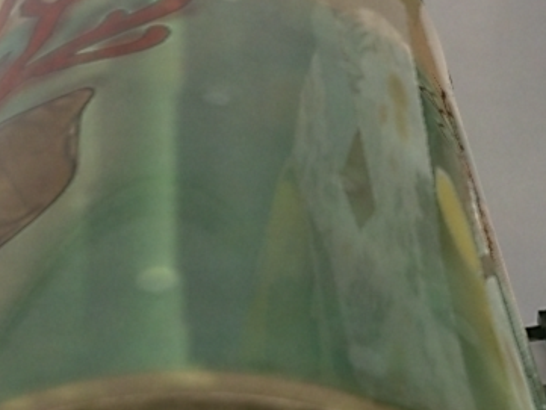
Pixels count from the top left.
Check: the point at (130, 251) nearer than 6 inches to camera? yes
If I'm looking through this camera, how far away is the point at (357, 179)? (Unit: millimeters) 128 millimeters
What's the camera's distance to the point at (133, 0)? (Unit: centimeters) 16.2 centimeters
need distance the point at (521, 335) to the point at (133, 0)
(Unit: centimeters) 6.6 centimeters
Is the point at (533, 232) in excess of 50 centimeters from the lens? yes
